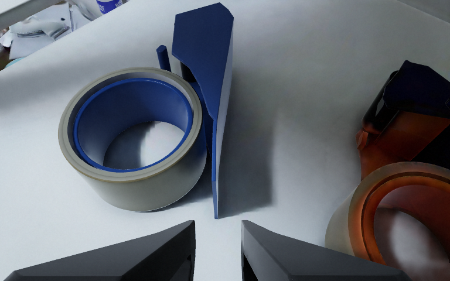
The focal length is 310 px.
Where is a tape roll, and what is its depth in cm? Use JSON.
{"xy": [152, 195], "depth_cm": 18.4}
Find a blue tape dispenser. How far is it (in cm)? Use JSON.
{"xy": [203, 54], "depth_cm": 20.2}
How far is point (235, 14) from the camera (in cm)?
32.3
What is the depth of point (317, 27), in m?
0.31
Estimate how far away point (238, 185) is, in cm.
21.8
